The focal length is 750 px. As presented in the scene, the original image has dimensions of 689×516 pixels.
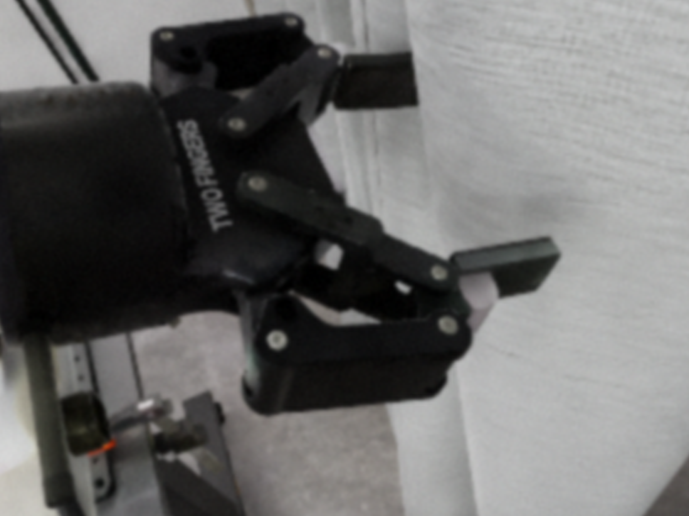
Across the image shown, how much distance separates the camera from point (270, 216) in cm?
21.4

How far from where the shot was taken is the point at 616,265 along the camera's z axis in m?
0.288

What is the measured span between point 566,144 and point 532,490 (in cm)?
36.5

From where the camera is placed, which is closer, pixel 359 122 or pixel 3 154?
pixel 3 154

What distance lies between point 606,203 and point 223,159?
0.130 metres

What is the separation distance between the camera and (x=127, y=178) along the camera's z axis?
0.607 feet

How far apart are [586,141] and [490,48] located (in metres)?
0.044

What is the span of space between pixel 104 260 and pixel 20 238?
21mm

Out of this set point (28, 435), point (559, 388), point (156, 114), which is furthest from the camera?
point (559, 388)

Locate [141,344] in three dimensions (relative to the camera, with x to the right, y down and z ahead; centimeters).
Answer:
(-52.6, 22.4, 190.8)

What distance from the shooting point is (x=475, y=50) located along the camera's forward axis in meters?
0.226

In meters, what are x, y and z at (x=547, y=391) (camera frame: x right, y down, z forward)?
(0.105, 0.069, 0.399)

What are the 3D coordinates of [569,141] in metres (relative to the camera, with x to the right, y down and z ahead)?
(0.070, -0.037, 0.241)

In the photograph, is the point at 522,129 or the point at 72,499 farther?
the point at 522,129

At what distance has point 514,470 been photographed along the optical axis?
0.520 meters

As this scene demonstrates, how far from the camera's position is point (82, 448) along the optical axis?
0.809 feet

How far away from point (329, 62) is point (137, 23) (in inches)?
74.85

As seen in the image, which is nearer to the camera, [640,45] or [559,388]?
[640,45]

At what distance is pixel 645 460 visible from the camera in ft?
1.461

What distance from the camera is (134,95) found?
19.9 cm

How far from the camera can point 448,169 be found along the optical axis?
0.288 metres

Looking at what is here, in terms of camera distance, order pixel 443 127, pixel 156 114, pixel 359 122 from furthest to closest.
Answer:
pixel 359 122 > pixel 443 127 > pixel 156 114

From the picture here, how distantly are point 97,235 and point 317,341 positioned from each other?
61 mm
